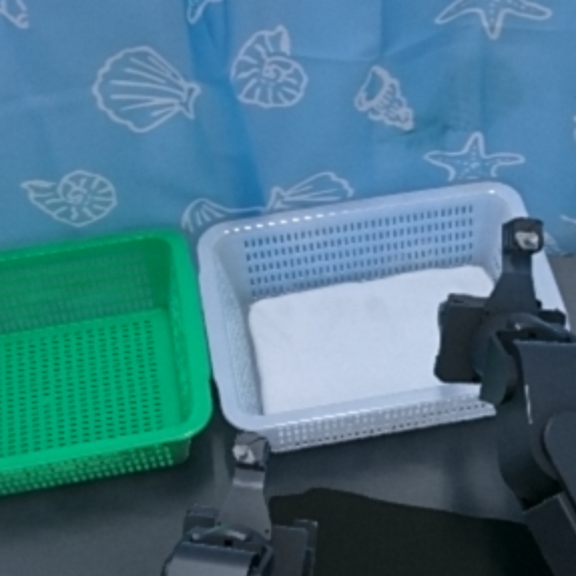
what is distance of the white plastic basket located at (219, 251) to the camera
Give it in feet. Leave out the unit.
4
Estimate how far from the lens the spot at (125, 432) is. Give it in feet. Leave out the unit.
4
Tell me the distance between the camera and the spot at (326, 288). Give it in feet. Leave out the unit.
4
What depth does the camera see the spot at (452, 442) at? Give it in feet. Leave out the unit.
4
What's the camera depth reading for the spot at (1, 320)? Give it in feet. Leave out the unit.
4
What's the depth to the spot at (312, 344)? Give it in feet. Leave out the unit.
4
